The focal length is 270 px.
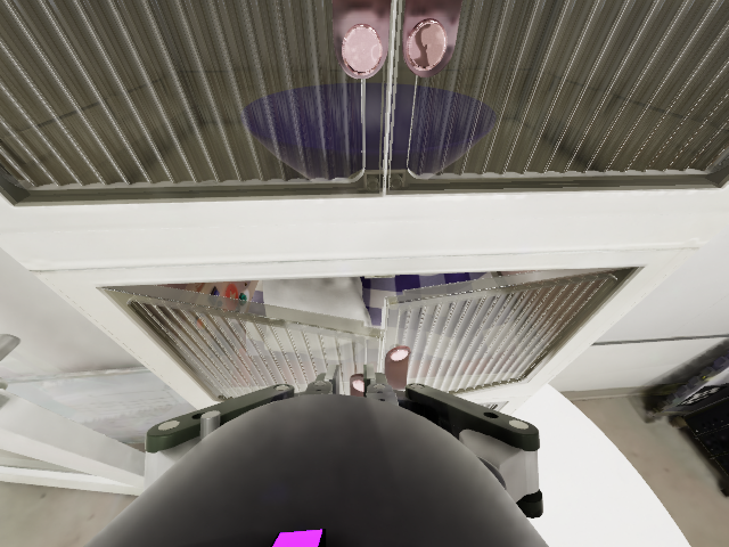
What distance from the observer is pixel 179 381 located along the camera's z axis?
283 mm

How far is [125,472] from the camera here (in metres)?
0.612

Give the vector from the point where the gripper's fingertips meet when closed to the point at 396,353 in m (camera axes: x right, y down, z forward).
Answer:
(0.034, -0.005, 0.035)

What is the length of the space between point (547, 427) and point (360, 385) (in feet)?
2.016

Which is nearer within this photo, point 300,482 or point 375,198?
point 300,482

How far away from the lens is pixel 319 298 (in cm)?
40.6

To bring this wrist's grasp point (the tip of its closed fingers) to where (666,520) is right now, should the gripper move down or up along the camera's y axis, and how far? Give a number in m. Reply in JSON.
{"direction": "down", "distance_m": 0.373}

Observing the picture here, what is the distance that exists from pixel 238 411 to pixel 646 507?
30.85 inches

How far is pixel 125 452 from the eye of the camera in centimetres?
59.7

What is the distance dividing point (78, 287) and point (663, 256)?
1.346ft

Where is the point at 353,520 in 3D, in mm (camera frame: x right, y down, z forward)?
(-1, 20, 21)

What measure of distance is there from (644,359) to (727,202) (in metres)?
1.352

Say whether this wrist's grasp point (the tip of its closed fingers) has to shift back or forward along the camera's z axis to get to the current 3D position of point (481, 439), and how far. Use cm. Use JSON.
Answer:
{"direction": "back", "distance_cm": 8.9}

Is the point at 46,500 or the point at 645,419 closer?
the point at 46,500

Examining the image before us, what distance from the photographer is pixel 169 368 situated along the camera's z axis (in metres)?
0.264

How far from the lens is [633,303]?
9.08 inches

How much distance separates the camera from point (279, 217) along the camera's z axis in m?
0.152

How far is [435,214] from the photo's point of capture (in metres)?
0.157

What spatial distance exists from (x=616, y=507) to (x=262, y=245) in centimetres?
76.4

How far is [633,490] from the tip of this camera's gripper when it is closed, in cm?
70.6

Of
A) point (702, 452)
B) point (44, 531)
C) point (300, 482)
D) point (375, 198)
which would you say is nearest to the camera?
point (300, 482)

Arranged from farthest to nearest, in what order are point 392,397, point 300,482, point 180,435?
point 392,397 > point 180,435 > point 300,482

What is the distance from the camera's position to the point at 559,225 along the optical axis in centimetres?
16.7

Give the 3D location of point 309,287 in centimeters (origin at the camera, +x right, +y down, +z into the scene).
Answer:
(-8.5, 2.2, 41.2)

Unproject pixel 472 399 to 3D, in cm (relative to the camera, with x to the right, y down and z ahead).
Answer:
(14.8, 17.3, 36.8)

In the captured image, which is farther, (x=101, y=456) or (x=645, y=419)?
(x=645, y=419)

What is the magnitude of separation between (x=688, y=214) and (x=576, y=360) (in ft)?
3.755
